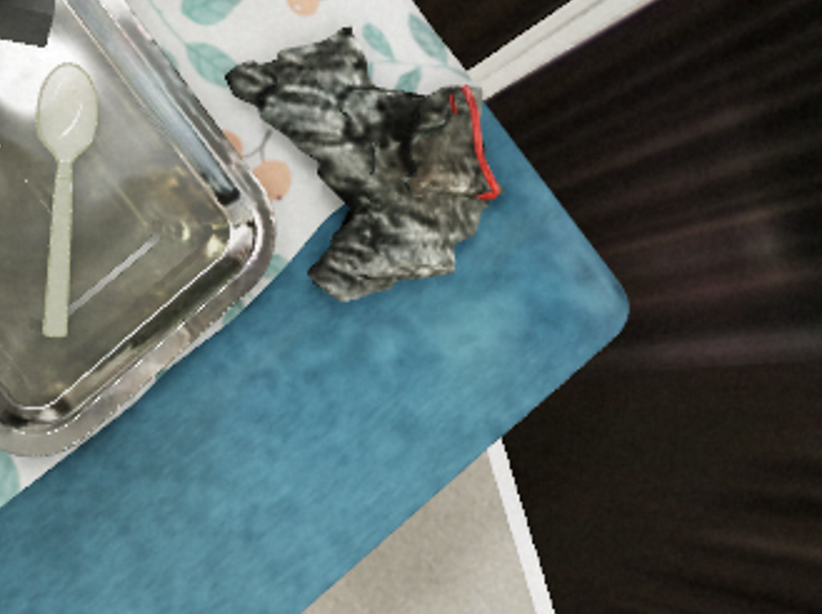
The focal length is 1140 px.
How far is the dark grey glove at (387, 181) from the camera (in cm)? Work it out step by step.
Physical size: about 13.9 cm
Endpoints: (335, 32), (421, 276)
Size in the image = sqrt((421 - 335)^2 + (276 - 32)^2) = 259 px
Distance = focal length * physical size / size in the image = 1140 * 13.9 / 259 = 61.2 cm
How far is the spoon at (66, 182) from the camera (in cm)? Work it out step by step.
Physical size: about 13.8 cm
Endpoints: (66, 63), (66, 336)
Size in the image = 336 - 63 = 273 px
Distance = focal length * physical size / size in the image = 1140 * 13.8 / 273 = 57.6 cm
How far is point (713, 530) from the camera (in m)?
1.00
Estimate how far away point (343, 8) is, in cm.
62.5
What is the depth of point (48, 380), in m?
0.57
